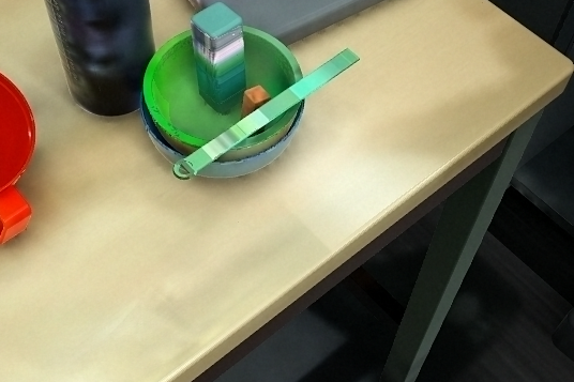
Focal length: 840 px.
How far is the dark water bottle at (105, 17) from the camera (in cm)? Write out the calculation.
Actual size ≈ 8.7 cm
Opposite edges: (51, 26), (150, 11)
Apparent size = sqrt((150 - 51)^2 + (26 - 11)^2) = 100 px
Depth = focal length * actual size / apparent size = 840 * 8.7 / 100 = 73.1 cm
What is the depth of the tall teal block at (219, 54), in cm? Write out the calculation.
Actual size ≈ 10.3 cm
Opposite edges: (214, 3), (225, 111)
Apparent size = sqrt((225 - 214)^2 + (111 - 3)^2) = 109 px
Depth = focal length * actual size / apparent size = 840 * 10.3 / 109 = 79.4 cm
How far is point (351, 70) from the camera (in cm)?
84.0
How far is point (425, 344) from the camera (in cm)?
142.8
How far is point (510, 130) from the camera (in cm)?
83.1
